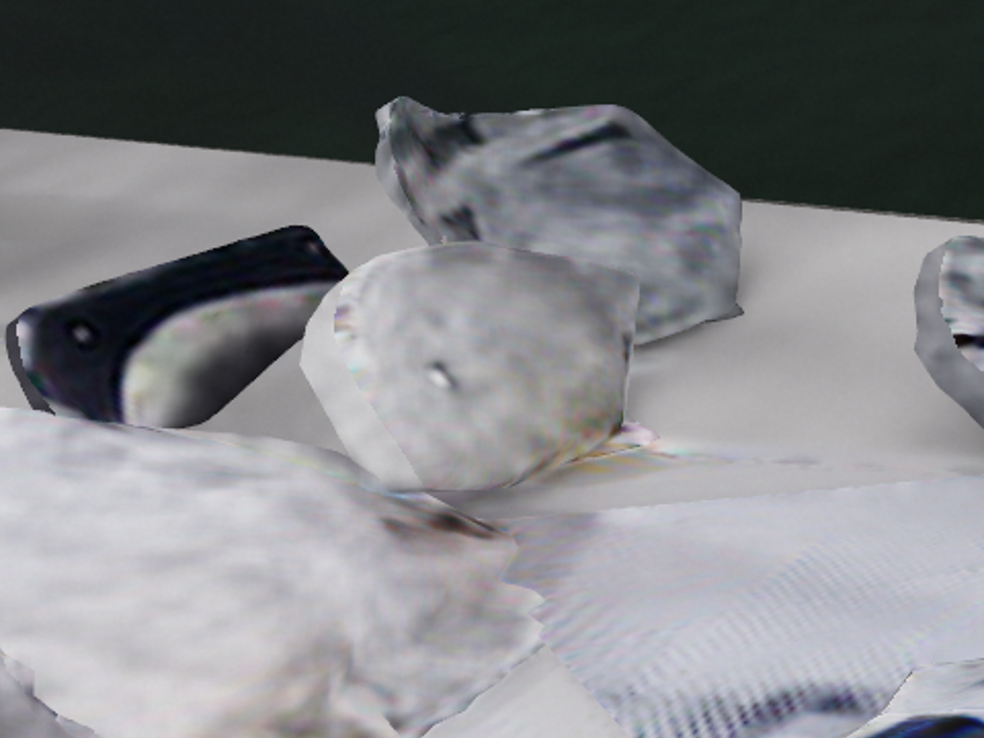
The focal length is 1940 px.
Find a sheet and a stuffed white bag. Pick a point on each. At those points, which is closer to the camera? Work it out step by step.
Sheet: pixel (823, 599), depth ≈ 122.0 cm
Stuffed white bag: pixel (429, 396), depth ≈ 137.3 cm
Comparison: 122.0 < 137.3
Closer: sheet
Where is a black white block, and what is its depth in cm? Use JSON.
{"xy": [132, 367], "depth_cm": 152.1}
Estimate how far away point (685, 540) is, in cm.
131.9
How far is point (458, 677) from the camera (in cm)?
123.2
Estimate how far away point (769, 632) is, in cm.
120.3
